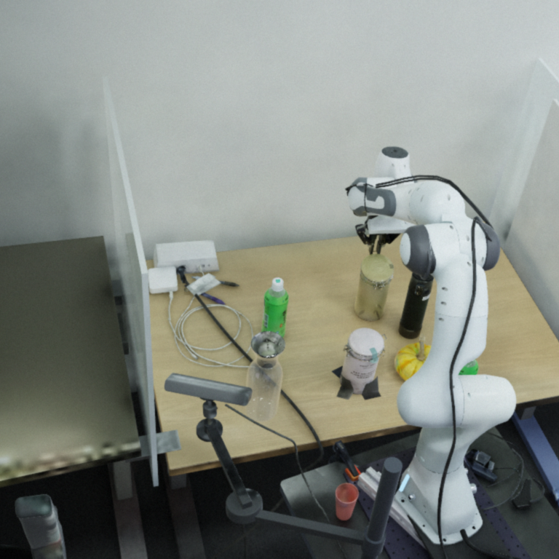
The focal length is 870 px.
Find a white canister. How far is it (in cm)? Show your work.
Location: (357, 357)
Endpoints: (350, 381), (373, 329)
Size in the image = sqrt((373 - 350)^2 + (381 - 329)^2) = 57 px
True size ≈ 15.4 cm
Depth = focal length * true size / size in the image = 870 * 15.4 / 57 = 235.1 cm
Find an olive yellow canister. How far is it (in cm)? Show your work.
Location: (378, 263)
Endpoints: (358, 284), (388, 288)
Size in the image = sqrt((388 - 358)^2 + (288 - 284)^2) = 30 px
True size ≈ 8.5 cm
Depth = focal length * true size / size in the image = 870 * 8.5 / 30 = 246.5 cm
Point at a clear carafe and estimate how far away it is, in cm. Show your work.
Location: (266, 402)
Endpoints: (246, 384), (281, 385)
Size in the image = sqrt((281 - 246)^2 + (385 - 384)^2) = 35 px
True size ≈ 8.8 cm
Depth = focal length * true size / size in the image = 870 * 8.8 / 35 = 218.7 cm
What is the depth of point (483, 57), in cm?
258.9
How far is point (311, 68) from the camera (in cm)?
242.7
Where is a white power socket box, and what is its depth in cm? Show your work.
Location: (204, 251)
Endpoints: (153, 260), (216, 255)
Size in the image = sqrt((216 - 153)^2 + (260 - 255)^2) = 63 px
True size ≈ 18.3 cm
Depth = focal length * true size / size in the image = 870 * 18.3 / 63 = 252.7 cm
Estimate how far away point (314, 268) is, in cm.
267.7
